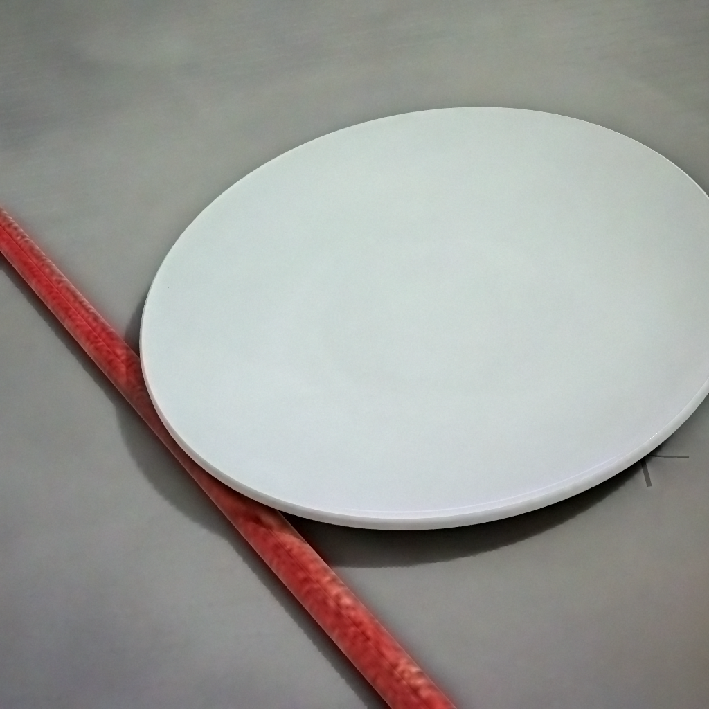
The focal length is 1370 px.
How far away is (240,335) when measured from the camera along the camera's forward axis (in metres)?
0.322

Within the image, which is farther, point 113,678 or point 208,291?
point 208,291

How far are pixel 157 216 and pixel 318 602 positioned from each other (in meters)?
0.145

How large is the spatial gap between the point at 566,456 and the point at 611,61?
15.5 centimetres

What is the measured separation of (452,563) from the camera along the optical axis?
0.273 m

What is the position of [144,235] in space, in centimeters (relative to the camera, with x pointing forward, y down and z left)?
(36.7, -3.2, 5.6)

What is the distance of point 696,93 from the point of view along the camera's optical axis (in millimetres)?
371

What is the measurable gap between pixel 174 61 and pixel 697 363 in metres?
0.213

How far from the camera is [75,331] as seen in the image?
0.336 m

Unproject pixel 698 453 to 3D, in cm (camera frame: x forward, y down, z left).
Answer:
(28.3, 2.1, -7.1)

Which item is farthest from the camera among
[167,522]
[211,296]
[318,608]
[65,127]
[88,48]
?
[88,48]

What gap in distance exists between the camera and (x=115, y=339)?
330 mm

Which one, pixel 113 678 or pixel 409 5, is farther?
pixel 409 5

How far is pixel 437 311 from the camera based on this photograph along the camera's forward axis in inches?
12.62

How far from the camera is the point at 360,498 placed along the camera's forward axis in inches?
10.86

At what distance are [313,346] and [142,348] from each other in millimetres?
39

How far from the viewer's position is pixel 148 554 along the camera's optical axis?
0.288m

